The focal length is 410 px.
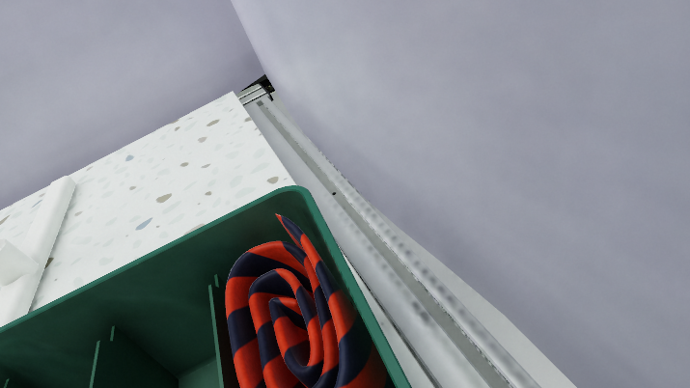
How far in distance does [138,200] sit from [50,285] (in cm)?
11.5

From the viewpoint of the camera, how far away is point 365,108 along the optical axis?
25.6 centimetres

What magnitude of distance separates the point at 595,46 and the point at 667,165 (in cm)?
3.2

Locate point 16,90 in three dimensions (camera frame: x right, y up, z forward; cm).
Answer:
(-41.9, 13.2, 51.7)

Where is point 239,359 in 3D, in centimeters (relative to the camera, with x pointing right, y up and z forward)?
(-4.1, -6.5, 15.9)

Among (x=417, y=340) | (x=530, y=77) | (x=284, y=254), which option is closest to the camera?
(x=530, y=77)

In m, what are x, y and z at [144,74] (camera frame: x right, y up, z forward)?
(-0.278, 0.165, 0.565)

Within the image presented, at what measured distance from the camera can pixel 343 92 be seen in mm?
277

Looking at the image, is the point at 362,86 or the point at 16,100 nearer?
the point at 362,86

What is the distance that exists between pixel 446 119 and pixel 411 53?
0.032 m

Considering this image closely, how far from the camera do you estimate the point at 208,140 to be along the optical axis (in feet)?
1.647

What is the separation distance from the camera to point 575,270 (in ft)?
0.501

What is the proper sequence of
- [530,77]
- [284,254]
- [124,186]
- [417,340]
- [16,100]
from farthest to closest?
1. [16,100]
2. [124,186]
3. [417,340]
4. [284,254]
5. [530,77]

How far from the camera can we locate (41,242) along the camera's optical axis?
0.408 m

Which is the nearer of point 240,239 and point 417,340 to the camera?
point 240,239

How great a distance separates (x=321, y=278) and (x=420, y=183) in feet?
0.333

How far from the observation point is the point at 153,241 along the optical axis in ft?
1.222

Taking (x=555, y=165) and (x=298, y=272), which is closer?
(x=555, y=165)

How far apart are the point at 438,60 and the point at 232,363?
152 millimetres

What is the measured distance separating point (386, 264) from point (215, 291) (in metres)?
0.126

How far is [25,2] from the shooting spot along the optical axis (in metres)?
0.482

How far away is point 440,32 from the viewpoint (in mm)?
151

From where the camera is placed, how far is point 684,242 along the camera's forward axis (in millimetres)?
104
